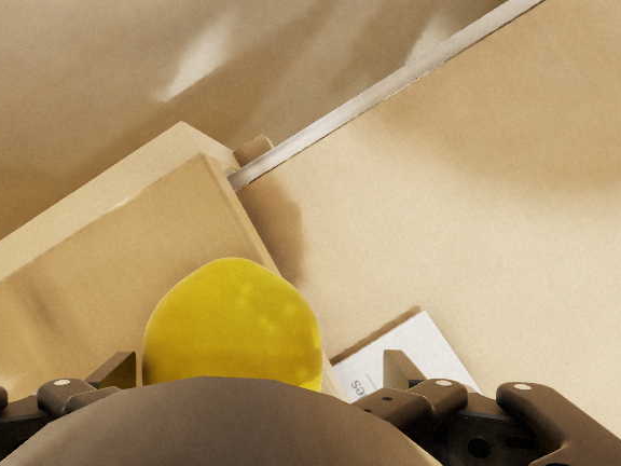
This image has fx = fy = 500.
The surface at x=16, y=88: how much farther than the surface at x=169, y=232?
7.6 cm
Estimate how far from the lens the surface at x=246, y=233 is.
21.3 cm
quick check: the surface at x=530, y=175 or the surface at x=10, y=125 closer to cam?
The surface at x=530, y=175
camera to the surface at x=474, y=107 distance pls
23.5 cm
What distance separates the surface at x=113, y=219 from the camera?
22.1 cm
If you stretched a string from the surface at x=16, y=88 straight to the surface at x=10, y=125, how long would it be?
4.0 cm
